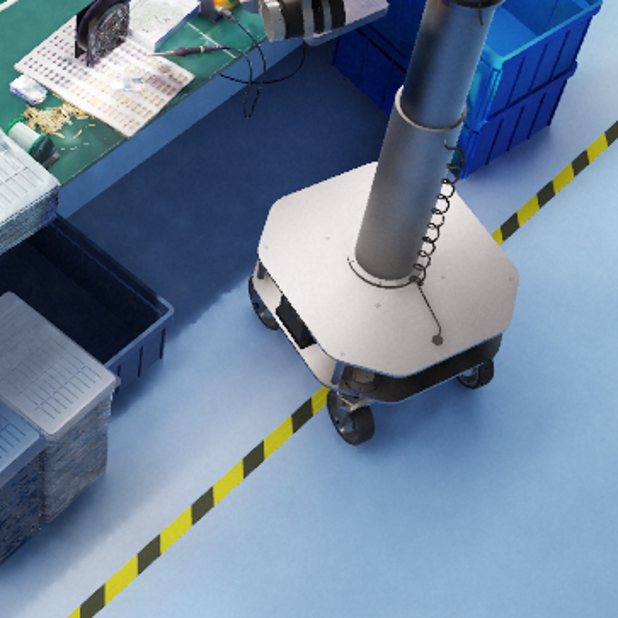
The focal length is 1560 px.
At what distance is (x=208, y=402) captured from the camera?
13.089ft

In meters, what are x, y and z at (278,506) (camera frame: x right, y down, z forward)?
(-0.076, 0.486, 3.843)

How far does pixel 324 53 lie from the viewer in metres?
4.78

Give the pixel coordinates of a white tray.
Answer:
(189, 5)

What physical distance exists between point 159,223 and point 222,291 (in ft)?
0.92

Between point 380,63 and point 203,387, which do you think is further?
point 380,63

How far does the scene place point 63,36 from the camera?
357.1 cm

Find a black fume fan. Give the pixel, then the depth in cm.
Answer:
[111, 14], 345.3 cm

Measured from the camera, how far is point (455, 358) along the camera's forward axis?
3.87 metres

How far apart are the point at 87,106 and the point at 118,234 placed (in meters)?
0.84

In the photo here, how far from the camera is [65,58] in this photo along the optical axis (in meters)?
3.53

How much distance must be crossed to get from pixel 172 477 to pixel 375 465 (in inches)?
20.26

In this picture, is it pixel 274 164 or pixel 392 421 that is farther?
pixel 274 164

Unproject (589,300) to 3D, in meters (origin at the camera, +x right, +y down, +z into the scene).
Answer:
(0.781, -0.024, 4.365)

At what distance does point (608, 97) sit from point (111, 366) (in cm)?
192.8

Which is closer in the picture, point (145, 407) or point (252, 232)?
point (145, 407)

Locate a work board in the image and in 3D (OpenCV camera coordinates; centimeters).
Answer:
(155, 89), at (-34.5, -49.5, 351.5)

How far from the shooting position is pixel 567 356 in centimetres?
424.0

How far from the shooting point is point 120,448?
12.709 feet

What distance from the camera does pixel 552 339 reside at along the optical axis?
13.996 feet
